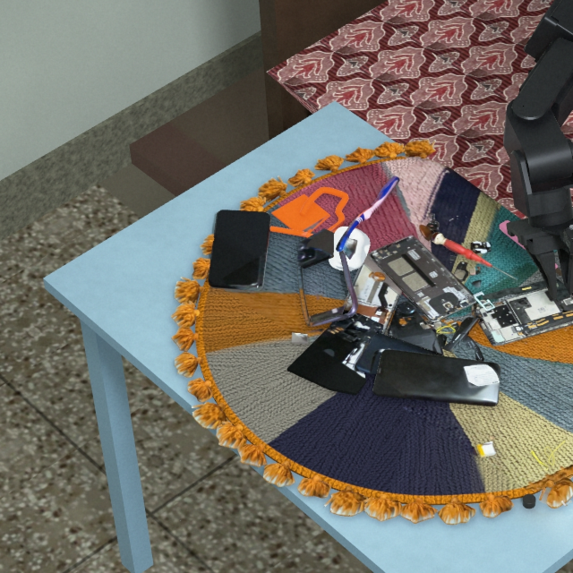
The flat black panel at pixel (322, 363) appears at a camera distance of 270 cm.
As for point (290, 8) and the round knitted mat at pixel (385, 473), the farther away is point (290, 8).
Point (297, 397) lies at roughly 267 cm from the camera.
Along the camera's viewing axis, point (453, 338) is 272 cm out.
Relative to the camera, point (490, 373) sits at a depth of 267 cm.
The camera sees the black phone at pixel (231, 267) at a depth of 283 cm.
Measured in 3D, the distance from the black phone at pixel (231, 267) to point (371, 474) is 40 cm.
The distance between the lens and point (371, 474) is 257 cm.
